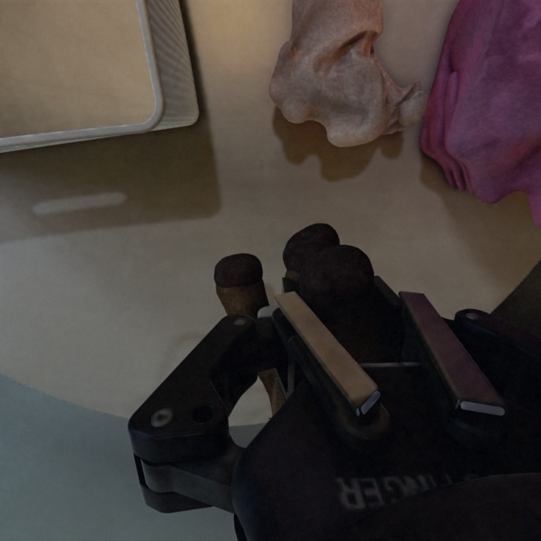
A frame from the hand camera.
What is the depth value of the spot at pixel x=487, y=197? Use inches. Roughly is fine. 11 inches.
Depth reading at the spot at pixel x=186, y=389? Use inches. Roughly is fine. 3 inches.
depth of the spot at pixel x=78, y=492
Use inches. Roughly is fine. 21 inches.
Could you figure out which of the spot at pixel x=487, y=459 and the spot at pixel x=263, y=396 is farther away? The spot at pixel x=263, y=396.
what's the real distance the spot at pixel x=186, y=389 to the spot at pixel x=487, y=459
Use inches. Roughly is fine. 3 inches.
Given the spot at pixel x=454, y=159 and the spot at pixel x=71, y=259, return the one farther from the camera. The spot at pixel x=71, y=259.
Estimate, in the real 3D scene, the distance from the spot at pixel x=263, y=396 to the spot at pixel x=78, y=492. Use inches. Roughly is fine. 16 inches.
